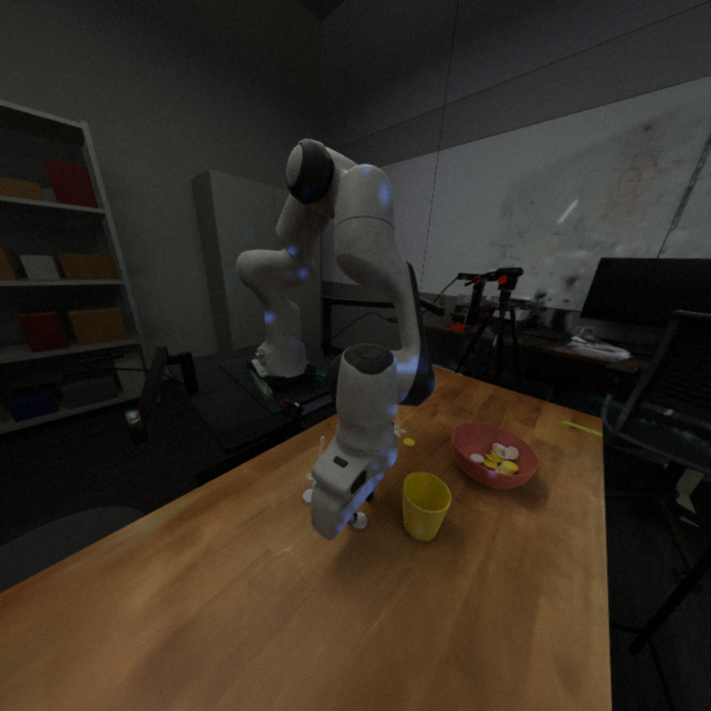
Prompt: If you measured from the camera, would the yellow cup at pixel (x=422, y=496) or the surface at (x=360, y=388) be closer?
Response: the surface at (x=360, y=388)

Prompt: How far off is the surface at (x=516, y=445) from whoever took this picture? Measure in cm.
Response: 57.4 cm

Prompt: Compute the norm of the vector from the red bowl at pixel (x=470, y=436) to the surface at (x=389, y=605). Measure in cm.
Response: 40.5 cm

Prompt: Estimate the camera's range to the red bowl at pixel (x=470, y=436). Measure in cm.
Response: 62.3 cm

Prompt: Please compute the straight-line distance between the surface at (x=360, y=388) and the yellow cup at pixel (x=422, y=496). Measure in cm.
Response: 27.9 cm

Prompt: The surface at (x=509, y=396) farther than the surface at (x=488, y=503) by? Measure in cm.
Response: 41.1 cm

